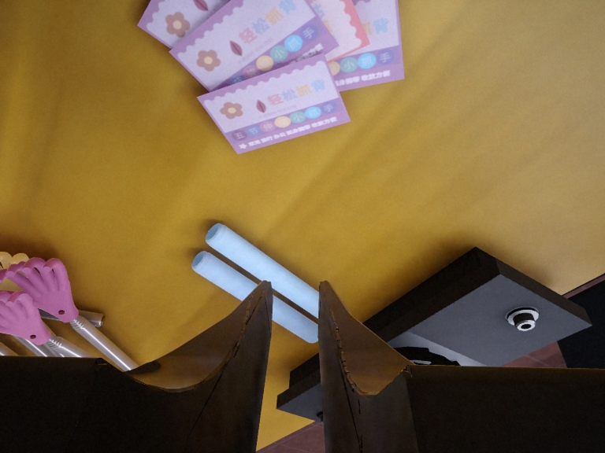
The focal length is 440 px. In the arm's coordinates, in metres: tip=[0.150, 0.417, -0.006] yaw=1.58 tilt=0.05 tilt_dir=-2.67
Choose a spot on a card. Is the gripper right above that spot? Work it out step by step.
Card: at (344, 10)
Going straight down, the gripper lands at: (304, 145)
Gap right in the image ≈ 0.014 m
Gap up in the image ≈ 0.059 m
Image right, in the arm's axes = (cos(yaw), sin(yaw)) = (cos(1.58), sin(1.58)) = (-0.009, 1.000)
Image up, in the arm's axes = (-sin(yaw), cos(yaw)) = (-1.000, -0.009)
Move = gap right × image right + gap up × image up = 0.014 × (-0.009, 1.000) + 0.059 × (-1.000, -0.009) = (-0.059, 0.013) m
New position = tip + move = (0.150, 0.417) + (-0.059, 0.013) = (0.091, 0.430) m
Length of the move = √((-0.059)² + 0.013²) = 0.060 m
Lined up (within 0.02 m)? 0.060 ≥ 0.02, so no
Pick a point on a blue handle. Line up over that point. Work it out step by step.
Blue handle: at (227, 278)
Going straight down, the gripper lands at: (304, 145)
Gap right in the image ≈ -0.044 m
Gap up in the image ≈ -0.085 m
Image right, in the arm's axes = (cos(yaw), sin(yaw)) = (cos(1.58), sin(1.58)) = (-0.009, 1.000)
Image up, in the arm's axes = (-sin(yaw), cos(yaw)) = (-1.000, -0.009)
Move = gap right × image right + gap up × image up = -0.044 × (-0.009, 1.000) + (-0.085) × (-1.000, -0.009) = (0.085, -0.043) m
New position = tip + move = (0.150, 0.417) + (0.085, -0.043) = (0.235, 0.374) m
Length of the move = √(0.085² + (-0.043)²) = 0.095 m
Lined up before moving (within 0.02 m)? 0.095 ≥ 0.02, so no
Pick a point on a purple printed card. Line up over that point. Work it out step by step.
Purple printed card: at (261, 109)
Going straight down, the gripper lands at: (304, 145)
Gap right in the image ≈ -0.018 m
Gap up in the image ≈ 0.020 m
Image right, in the arm's axes = (cos(yaw), sin(yaw)) = (cos(1.58), sin(1.58)) = (-0.009, 1.000)
Image up, in the arm's axes = (-sin(yaw), cos(yaw)) = (-1.000, -0.009)
Move = gap right × image right + gap up × image up = -0.018 × (-0.009, 1.000) + 0.020 × (-1.000, -0.009) = (-0.020, -0.018) m
New position = tip + move = (0.150, 0.417) + (-0.020, -0.018) = (0.130, 0.399) m
Length of the move = √((-0.020)² + (-0.018)²) = 0.027 m
Lined up before moving (within 0.02 m)? 0.027 ≥ 0.02, so no
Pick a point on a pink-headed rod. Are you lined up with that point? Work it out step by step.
Pink-headed rod: at (15, 314)
Going straight down, the gripper lands at: (304, 145)
Gap right in the image ≈ -0.172 m
Gap up in the image ≈ -0.107 m
Image right, in the arm's axes = (cos(yaw), sin(yaw)) = (cos(1.58), sin(1.58)) = (-0.009, 1.000)
Image up, in the arm's axes = (-sin(yaw), cos(yaw)) = (-1.000, -0.009)
Move = gap right × image right + gap up × image up = -0.172 × (-0.009, 1.000) + (-0.107) × (-1.000, -0.009) = (0.109, -0.171) m
New position = tip + move = (0.150, 0.417) + (0.109, -0.171) = (0.259, 0.246) m
Length of the move = √(0.109² + (-0.171)²) = 0.203 m
Lined up (within 0.02 m)? 0.203 ≥ 0.02, so no
